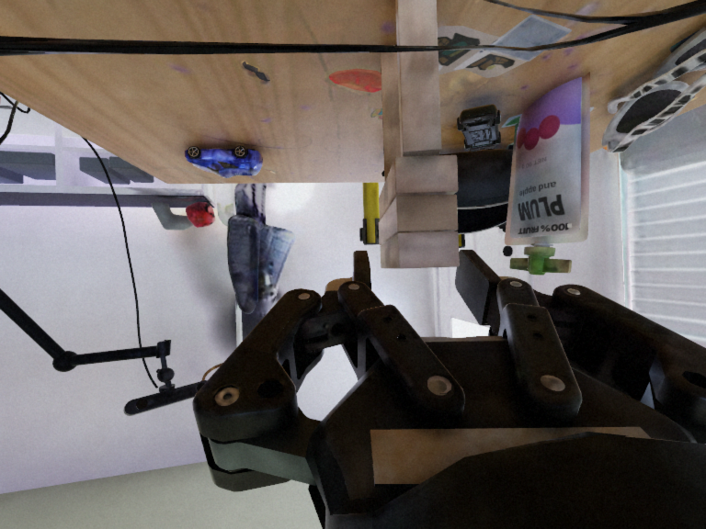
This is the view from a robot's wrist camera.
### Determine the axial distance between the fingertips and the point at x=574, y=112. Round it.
Looks like 0.08m.

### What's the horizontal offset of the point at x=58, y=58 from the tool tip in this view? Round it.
Estimate: 0.19m left.

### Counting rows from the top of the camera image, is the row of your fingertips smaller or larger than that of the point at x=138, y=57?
The row number is larger for the fingertips.

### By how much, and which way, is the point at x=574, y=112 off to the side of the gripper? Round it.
Best guess: 0.12m right.

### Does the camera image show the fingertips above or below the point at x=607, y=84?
The fingertips appear below the point at x=607, y=84 in the camera image.

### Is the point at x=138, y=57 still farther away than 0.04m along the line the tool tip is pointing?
yep

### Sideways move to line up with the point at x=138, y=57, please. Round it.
That's 0.15m left.

